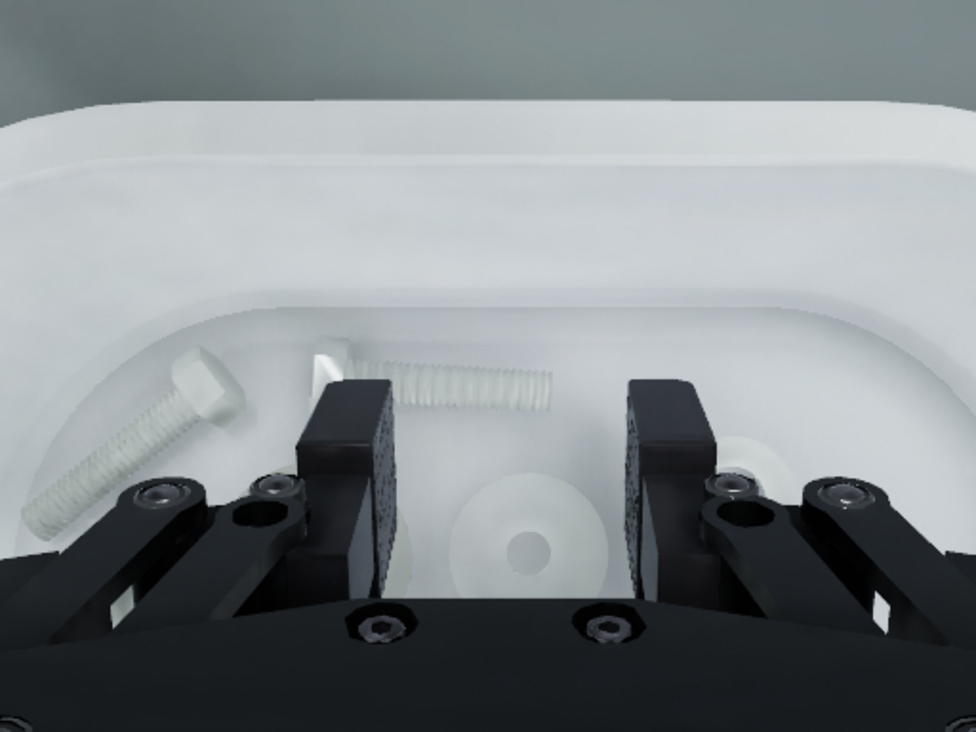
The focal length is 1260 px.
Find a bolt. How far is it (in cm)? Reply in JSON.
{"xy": [527, 393], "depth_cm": 16.7}
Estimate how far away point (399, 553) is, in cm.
16.8
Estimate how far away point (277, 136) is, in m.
0.11
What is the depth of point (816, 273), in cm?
15.9
